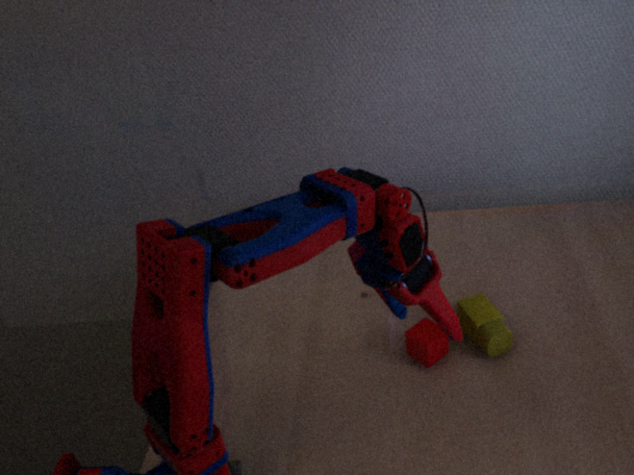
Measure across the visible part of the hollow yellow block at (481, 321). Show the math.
True span ≈ 6.8 cm
Opposite edges: (463, 299), (505, 351)
Apparent span = sqrt((505 - 463)^2 + (351 - 299)^2) = 67 px
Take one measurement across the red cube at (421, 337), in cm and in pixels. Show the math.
True span ≈ 4.3 cm
Opposite edges: (412, 326), (439, 360)
Apparent span = sqrt((439 - 412)^2 + (360 - 326)^2) = 43 px
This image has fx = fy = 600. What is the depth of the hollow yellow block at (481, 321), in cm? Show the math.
Distance = focal length * true span / apparent span = 600 * 6.8 / 67 = 60.9 cm
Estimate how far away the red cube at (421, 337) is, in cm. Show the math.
Distance = focal length * true span / apparent span = 600 * 4.3 / 43 = 60.0 cm
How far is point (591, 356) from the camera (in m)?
0.581
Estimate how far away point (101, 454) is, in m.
1.247
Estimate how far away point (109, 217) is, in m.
0.889
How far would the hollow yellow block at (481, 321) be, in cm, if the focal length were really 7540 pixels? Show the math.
Distance = focal length * true span / apparent span = 7540 * 6.8 / 67 = 765.3 cm
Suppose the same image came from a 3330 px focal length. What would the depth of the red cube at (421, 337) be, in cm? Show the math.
Distance = focal length * true span / apparent span = 3330 * 4.3 / 43 = 333.0 cm
